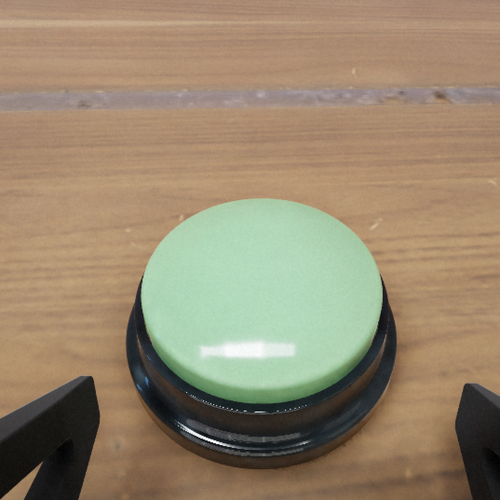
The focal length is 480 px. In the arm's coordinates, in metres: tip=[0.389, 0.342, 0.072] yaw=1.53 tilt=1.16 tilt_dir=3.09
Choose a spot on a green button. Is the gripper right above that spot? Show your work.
Green button: pixel (288, 356)
Spot straight below the gripper: (278, 411)
Gap right in the picture ~ 0.002 m
Gap up in the picture ~ 0.009 m
Picture right, in the arm's axes = (cos(yaw), sin(yaw)) = (cos(1.53), sin(1.53)) = (0.041, 0.999)
Picture up, in the arm's axes = (-sin(yaw), cos(yaw)) = (-0.999, 0.041)
Move = gap right * picture right + gap up * picture up = 0.002 * (0.041, 0.999) + 0.009 * (-0.999, 0.041) = (-0.009, 0.002) m
New position = tip + move = (0.389, 0.342) + (-0.009, 0.002) = (0.380, 0.344) m
Distance to move = sqrt((-0.009)**2 + 0.002**2) = 0.009 m
Lined up (within 0.02 m)? 0.009 < 0.02, so yes
